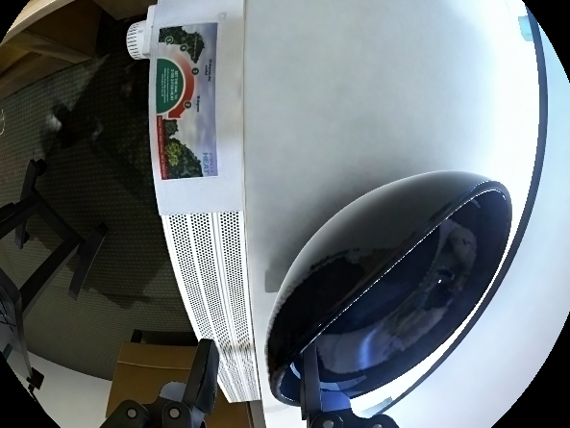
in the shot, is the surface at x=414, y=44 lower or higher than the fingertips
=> The surface at x=414, y=44 is higher in the shot.
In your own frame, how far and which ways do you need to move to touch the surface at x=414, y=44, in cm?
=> 11 cm right, 17 cm up and 7 cm forward, relative to the hand.
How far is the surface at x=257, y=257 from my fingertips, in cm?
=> About 6 cm from the surface at x=257, y=257.
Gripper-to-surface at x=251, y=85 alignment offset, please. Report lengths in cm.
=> I'd say 0 cm left and 13 cm up.
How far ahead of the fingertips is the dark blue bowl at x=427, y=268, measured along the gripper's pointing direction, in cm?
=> Close to 6 cm.
